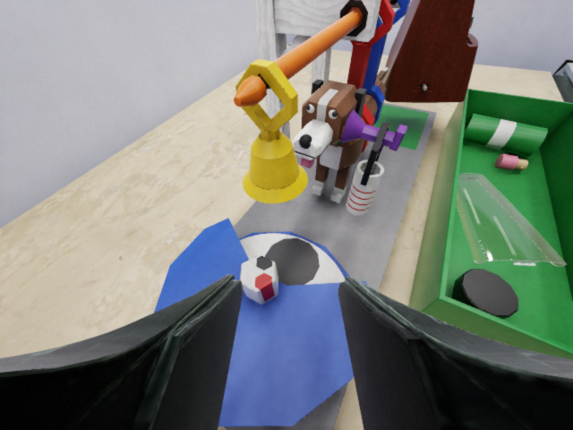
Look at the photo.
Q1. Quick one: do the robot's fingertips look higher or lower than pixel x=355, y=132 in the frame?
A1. In the frame, the robot's fingertips appear lower than pixel x=355, y=132.

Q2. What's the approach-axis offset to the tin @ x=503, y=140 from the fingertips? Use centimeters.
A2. 26.7 centimeters or so.

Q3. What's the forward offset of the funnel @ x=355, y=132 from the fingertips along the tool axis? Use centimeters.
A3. 10.5 centimeters in the pointing direction.

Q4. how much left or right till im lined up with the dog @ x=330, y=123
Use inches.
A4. That's 1.2 inches to the right.

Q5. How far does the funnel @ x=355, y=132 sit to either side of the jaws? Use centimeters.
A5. Probably 5.0 centimeters to the right.

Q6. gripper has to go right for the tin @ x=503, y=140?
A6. Yep.

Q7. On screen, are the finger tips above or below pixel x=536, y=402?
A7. The finger tips appear above pixel x=536, y=402 in the shot.

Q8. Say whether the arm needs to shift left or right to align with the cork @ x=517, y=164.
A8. It's right for the cork @ x=517, y=164.

